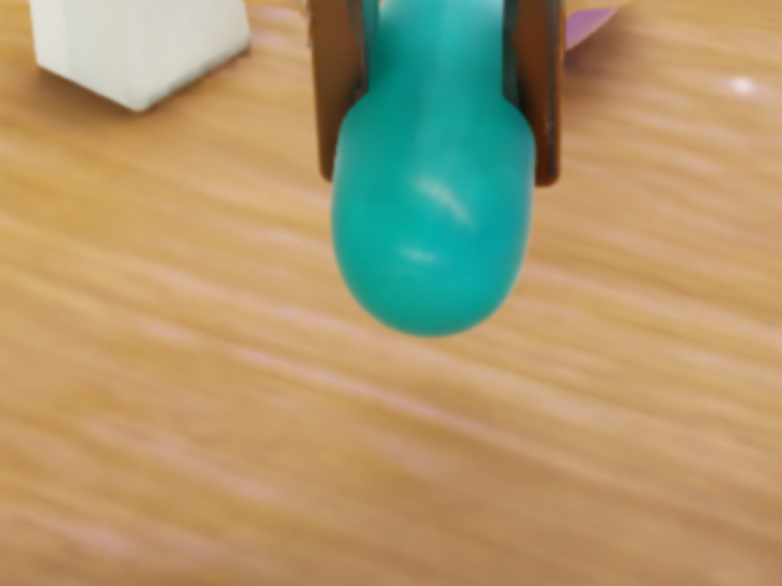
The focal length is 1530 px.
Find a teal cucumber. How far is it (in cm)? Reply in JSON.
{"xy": [414, 266], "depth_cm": 17.4}
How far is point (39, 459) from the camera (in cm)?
24.2
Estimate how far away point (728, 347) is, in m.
0.257
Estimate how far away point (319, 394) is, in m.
0.252
